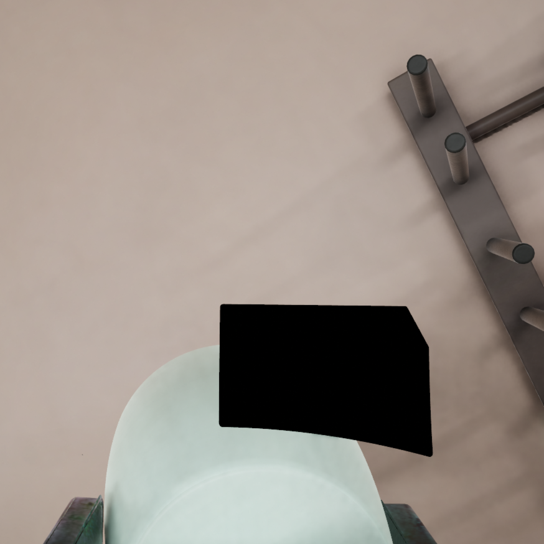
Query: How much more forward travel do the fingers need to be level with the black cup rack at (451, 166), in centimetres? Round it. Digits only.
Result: 13
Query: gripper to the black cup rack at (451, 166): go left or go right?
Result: right
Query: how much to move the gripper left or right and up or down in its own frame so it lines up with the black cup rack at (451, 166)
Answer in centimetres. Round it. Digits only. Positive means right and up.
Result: (10, 11)
